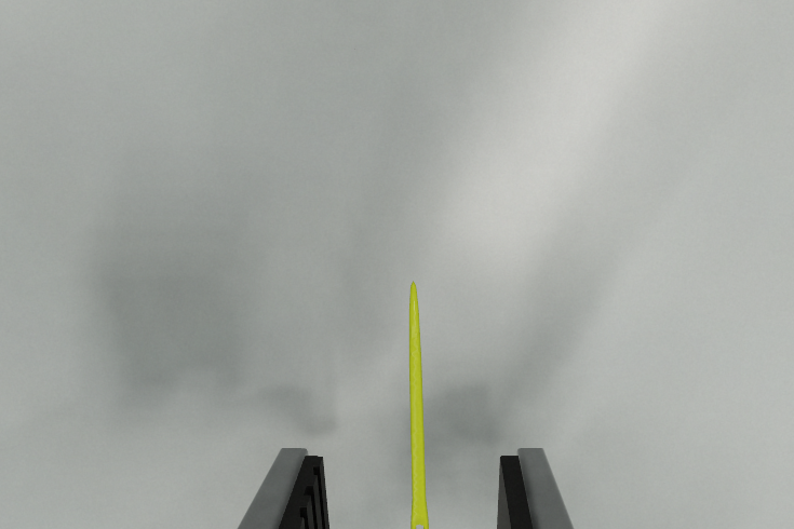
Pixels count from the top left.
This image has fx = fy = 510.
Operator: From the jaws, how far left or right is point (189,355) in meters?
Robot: About 0.048m left.
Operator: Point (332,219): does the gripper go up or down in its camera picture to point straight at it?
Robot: Go up.
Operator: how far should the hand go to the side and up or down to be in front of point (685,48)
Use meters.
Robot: That's 0.047m right and 0.075m up.
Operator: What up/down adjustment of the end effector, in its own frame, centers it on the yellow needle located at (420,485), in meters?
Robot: It's 0.017m down in the gripper's frame.
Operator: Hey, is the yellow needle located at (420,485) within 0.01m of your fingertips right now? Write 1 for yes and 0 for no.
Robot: 0
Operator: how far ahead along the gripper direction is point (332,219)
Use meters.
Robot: Approximately 0.025m.
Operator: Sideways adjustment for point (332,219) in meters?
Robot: I'd say 0.016m left.
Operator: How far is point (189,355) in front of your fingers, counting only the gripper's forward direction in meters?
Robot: Point (189,355): 0.026m.
